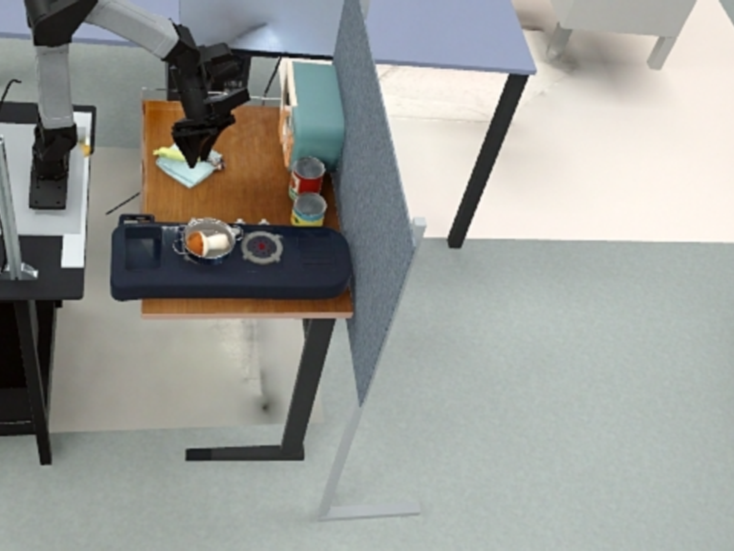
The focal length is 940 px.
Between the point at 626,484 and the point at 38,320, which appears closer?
the point at 38,320

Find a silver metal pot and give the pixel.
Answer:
(214, 254)

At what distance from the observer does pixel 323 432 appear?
2.461m

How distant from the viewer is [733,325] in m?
2.973

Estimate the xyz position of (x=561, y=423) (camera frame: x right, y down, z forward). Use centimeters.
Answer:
(54.4, 41.2, 261.5)

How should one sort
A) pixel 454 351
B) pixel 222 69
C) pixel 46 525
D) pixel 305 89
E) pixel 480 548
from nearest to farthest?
pixel 222 69 → pixel 305 89 → pixel 46 525 → pixel 480 548 → pixel 454 351

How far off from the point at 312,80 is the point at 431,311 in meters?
0.957

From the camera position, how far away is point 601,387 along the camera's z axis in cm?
271.8

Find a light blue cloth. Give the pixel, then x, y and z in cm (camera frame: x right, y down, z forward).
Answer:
(172, 166), at (-41.0, -23.0, 200.3)

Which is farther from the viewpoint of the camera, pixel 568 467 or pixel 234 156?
pixel 568 467

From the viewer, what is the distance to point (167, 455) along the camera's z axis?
2.342m

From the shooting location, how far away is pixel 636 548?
94.90 inches

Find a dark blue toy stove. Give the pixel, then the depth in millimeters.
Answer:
(269, 253), 1859 millimeters

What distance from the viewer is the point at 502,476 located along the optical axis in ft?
8.114

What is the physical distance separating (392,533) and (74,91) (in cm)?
176.7

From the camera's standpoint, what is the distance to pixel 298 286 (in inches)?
71.88

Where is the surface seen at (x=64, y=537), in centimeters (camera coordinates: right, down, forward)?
(-68.5, 59.6, 217.0)

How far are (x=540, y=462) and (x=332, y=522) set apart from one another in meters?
0.599

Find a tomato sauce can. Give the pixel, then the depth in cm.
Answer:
(302, 184), 197.0 cm

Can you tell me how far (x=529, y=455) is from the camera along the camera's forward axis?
2.530 m

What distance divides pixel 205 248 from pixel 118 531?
2.651 feet
